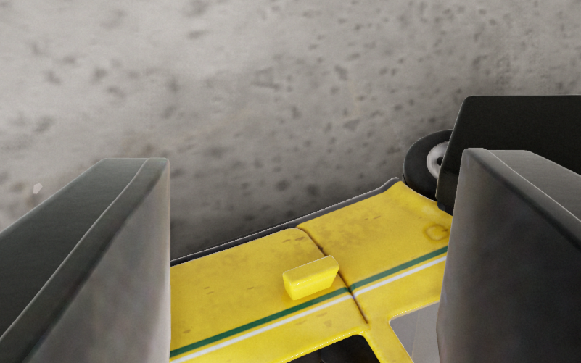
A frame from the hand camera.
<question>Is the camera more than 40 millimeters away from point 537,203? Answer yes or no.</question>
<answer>Yes.</answer>
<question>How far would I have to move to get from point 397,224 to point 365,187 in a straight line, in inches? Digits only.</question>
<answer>1.3</answer>
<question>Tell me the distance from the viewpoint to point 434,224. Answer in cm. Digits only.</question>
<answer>10.7</answer>
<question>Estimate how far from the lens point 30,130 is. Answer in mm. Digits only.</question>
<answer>109</answer>
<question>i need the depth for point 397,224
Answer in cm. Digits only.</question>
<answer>10.7</answer>
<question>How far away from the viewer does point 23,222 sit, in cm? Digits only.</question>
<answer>5.1</answer>
